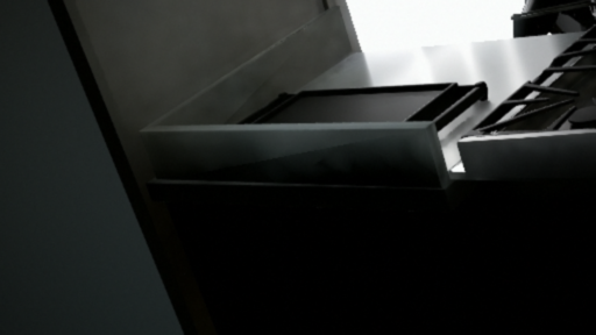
In this image, the depth of the point at (x=589, y=252) is roughly 1.51 metres.
In this image, the depth of the point at (x=473, y=162) is roughly 1.58 metres.
In this image, the depth of the point at (x=303, y=2) is roughly 2.41 metres.
In this image, the depth of the point at (x=370, y=258) is roughly 1.79 metres.
In this image, the depth of the point at (x=410, y=61) is roughly 2.28 metres.
